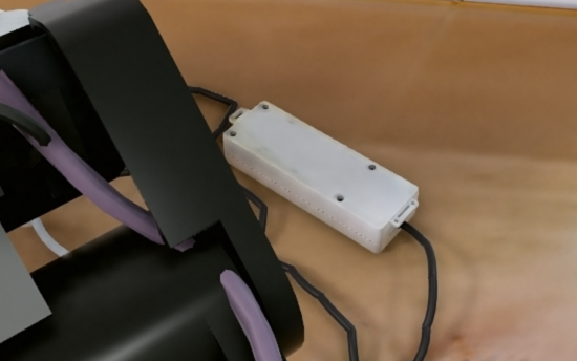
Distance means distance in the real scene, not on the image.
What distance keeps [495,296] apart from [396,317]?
7.6 centimetres

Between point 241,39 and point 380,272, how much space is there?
0.951 feet

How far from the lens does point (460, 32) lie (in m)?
0.798

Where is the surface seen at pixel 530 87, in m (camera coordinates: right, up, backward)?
(0.217, 0.083, -0.745)

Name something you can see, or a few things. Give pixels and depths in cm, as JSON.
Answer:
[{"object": "black cord", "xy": [353, 353], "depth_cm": 55.5}, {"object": "white power strip", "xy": [358, 191], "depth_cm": 62.7}]

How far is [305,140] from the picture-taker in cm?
66.4

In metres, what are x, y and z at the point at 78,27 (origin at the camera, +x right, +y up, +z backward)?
(-0.056, 0.041, -0.229)

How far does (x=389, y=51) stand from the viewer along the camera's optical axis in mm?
780

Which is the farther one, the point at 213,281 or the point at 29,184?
the point at 29,184

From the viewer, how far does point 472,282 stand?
0.609 meters

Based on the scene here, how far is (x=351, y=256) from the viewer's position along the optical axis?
24.67 inches

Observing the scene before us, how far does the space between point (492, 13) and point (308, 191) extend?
31.1 cm

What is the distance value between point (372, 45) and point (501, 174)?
188 millimetres

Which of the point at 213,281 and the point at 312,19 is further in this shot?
the point at 312,19

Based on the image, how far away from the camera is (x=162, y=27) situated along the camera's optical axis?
2.649 feet

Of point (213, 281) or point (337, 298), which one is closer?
point (213, 281)

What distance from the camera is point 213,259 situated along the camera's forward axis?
0.237 meters

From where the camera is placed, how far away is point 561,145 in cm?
69.8
